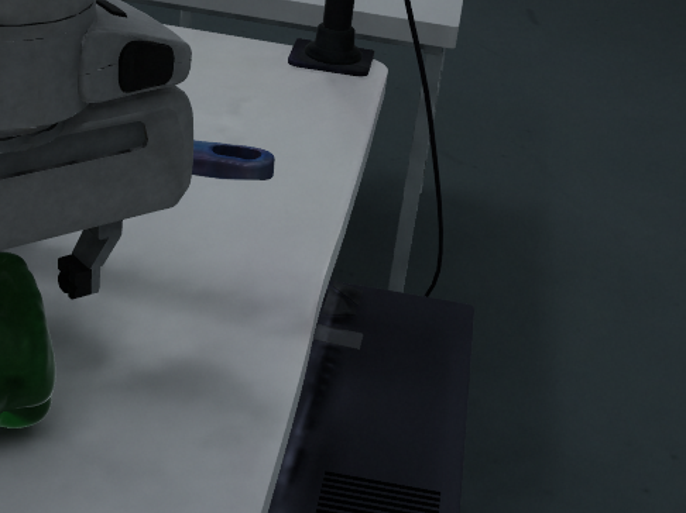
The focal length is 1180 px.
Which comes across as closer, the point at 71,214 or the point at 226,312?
the point at 71,214

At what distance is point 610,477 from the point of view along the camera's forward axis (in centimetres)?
183.3

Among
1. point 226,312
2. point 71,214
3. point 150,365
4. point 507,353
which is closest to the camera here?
point 71,214

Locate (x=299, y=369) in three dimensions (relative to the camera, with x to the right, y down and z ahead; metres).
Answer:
(-0.025, 0.065, 0.674)

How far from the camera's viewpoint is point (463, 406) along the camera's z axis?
1229 mm

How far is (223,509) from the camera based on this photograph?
56.5 centimetres

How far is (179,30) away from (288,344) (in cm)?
54.1

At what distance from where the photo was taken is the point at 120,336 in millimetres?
682

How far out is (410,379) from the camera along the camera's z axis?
1.26 metres

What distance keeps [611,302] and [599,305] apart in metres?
0.03

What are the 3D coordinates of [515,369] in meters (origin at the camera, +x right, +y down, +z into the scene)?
(0.302, 0.198, 2.064)

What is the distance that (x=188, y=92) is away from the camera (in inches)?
39.93

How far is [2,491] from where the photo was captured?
1.829 ft

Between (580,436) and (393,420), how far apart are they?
0.81 m

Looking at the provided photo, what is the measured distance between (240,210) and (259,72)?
27.4cm

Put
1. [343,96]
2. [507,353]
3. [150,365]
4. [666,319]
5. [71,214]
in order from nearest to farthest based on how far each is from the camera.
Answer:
[71,214]
[150,365]
[343,96]
[507,353]
[666,319]

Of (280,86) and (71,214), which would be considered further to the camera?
(280,86)

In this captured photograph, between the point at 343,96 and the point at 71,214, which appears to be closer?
the point at 71,214

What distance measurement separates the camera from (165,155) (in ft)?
1.92

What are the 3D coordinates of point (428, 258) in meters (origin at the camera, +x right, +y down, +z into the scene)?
(0.171, 0.004, 2.379)

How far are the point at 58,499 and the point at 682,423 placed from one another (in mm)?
1599

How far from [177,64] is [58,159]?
0.07 meters

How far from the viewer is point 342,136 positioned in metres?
0.97
